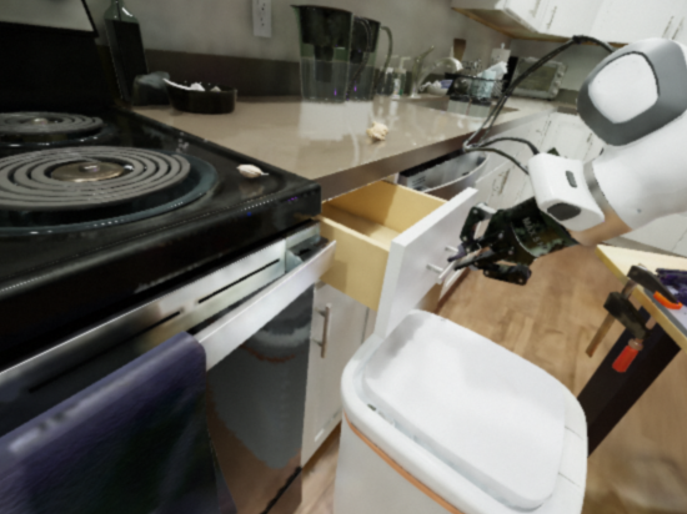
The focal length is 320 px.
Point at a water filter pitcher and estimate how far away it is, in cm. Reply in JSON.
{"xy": [314, 26], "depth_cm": 94.2}
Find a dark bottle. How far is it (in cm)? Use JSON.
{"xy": [129, 25], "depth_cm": 65.0}
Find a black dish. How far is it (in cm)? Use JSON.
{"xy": [195, 102], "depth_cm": 66.2}
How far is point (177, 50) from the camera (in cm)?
80.1
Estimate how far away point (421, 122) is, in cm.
93.3
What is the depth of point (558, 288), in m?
1.94
